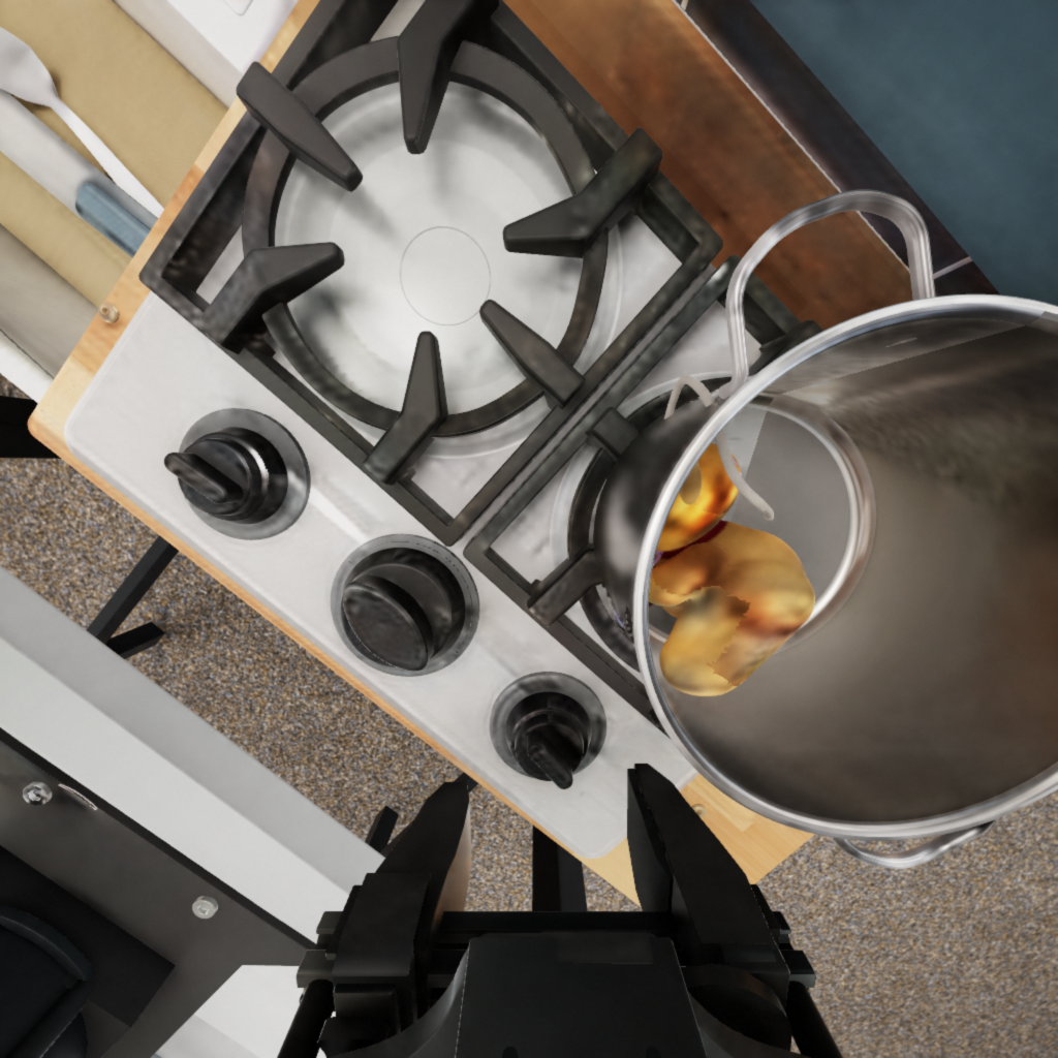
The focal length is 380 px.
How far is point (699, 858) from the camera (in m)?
0.086
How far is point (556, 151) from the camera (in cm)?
11.5
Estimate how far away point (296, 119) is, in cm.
10.8
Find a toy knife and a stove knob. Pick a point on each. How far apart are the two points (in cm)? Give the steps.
Toy knife: at (122, 213), depth ≈ 22.0 cm
Stove knob: at (543, 743), depth ≈ 14.1 cm
Gap across the image ≈ 35.6 cm
Depth gap = 22.0 − 14.1 = 7.9 cm
Straight-line distance = √(gap across the image² + depth gap²) = √(35.6² + 7.9²) = 36.5 cm
